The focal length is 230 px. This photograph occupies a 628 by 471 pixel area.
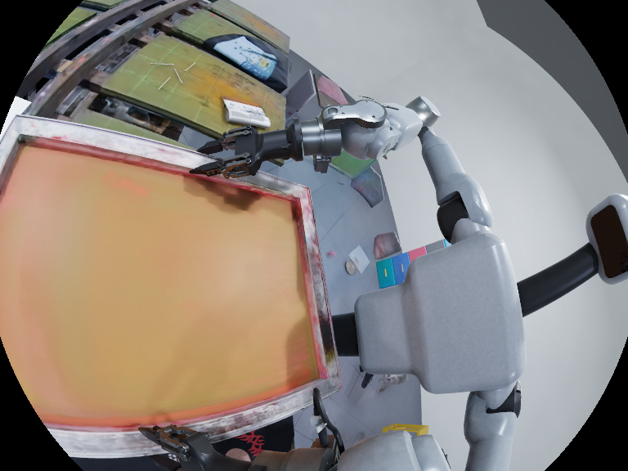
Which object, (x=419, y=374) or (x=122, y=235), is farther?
(x=419, y=374)

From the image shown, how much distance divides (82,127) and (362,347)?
2.336 ft

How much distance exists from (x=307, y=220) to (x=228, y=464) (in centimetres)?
45.9

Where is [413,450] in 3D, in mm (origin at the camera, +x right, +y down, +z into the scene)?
(71, 154, 99)

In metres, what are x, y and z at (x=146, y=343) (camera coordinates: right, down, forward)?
(-0.225, 0.145, 0.223)

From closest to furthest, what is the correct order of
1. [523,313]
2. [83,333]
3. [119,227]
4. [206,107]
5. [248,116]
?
[83,333] → [119,227] → [523,313] → [206,107] → [248,116]

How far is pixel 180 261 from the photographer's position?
302 millimetres

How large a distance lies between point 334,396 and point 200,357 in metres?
1.786

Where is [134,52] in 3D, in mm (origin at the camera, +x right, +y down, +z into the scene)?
(-606, -617, 411)

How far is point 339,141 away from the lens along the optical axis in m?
0.337

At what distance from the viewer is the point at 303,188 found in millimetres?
536

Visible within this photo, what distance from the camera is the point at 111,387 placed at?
0.160 m

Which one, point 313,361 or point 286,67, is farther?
point 286,67

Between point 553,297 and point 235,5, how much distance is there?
2017 mm

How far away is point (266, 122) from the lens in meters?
0.643

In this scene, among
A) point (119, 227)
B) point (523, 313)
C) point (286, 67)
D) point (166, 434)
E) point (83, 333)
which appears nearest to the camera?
point (166, 434)

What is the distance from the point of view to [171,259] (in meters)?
0.292

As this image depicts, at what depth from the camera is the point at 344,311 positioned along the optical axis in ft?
6.663

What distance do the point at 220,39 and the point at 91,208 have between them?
0.905 meters

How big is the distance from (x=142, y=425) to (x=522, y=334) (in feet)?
1.964

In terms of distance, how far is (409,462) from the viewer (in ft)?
0.283

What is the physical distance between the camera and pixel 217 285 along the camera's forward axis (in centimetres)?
33.3

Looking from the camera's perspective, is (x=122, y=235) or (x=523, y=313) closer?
(x=122, y=235)
